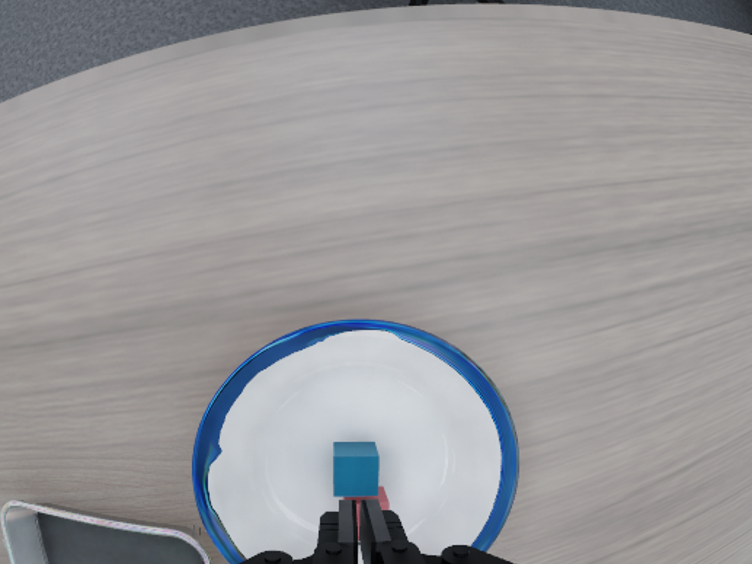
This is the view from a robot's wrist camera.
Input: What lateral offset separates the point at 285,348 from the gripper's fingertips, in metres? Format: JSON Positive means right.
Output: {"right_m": -0.029}
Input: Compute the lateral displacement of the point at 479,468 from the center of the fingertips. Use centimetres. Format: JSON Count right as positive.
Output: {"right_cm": 5.9}
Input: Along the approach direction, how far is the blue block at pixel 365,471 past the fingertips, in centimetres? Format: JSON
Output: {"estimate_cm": 3.0}
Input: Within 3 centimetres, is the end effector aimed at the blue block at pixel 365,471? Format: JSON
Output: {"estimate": true}
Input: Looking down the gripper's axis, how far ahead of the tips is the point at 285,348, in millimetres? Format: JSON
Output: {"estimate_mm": 21}
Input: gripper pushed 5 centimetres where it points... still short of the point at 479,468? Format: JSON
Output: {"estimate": false}
